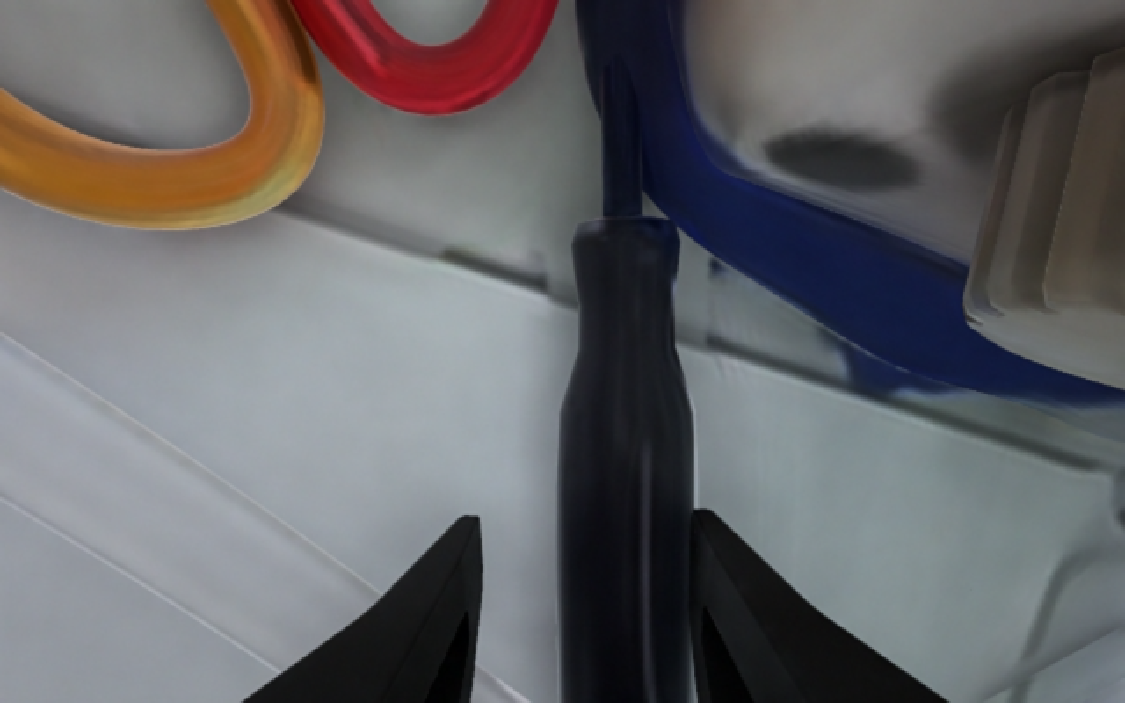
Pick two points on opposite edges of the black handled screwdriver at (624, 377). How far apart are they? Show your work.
Actual size ≈ 1.8 cm
Edge pixels: (569, 377), (685, 377)
Apparent size = 685 - 569 = 116 px
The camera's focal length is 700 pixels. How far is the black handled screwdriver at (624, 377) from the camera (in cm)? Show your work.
Distance = focal length * actual size / apparent size = 700 * 1.8 / 116 = 10.9 cm
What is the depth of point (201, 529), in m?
0.10
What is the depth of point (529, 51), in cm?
10.8
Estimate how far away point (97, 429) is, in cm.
9.9
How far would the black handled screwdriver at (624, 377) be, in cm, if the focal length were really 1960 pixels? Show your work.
Distance = focal length * actual size / apparent size = 1960 * 1.8 / 116 = 30.4 cm
